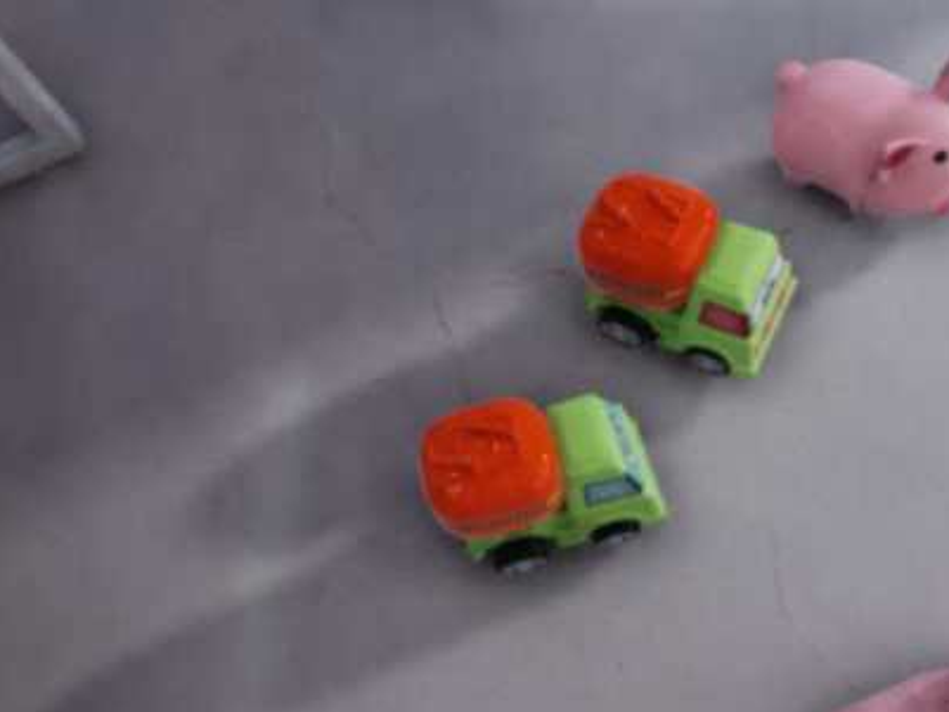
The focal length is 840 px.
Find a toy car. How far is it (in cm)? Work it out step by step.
Position in the image: (654, 270)
Edges: (579, 231), (778, 322)
Apparent span = sqrt((778 - 579)**2 + (322 - 231)**2) = 219 px
Real span ~ 5.3 cm
Depth = focal length * real span / apparent span = 840 * 5.3 / 219 = 20.3 cm
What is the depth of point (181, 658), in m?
0.216
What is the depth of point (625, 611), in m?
0.194
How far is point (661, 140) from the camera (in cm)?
24.1
